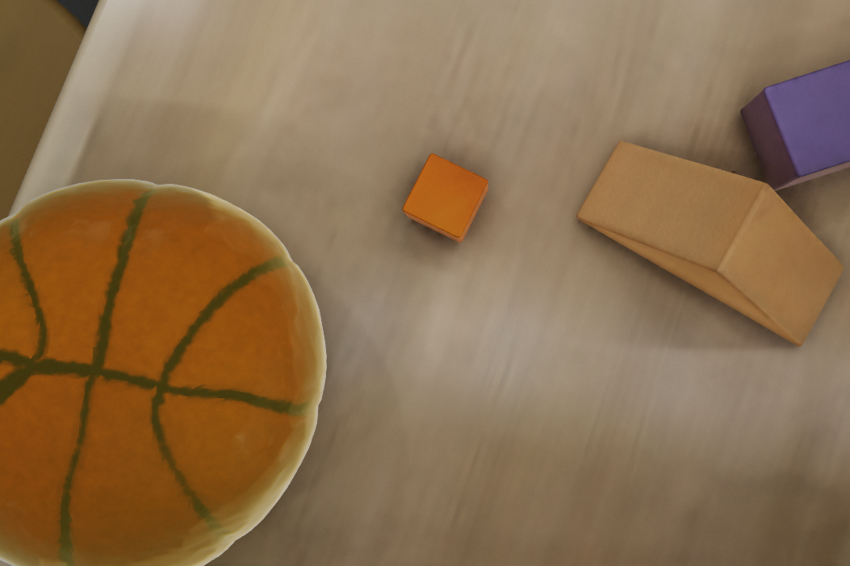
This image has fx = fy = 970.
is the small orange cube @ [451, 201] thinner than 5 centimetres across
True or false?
True.
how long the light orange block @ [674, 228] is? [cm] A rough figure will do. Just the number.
10
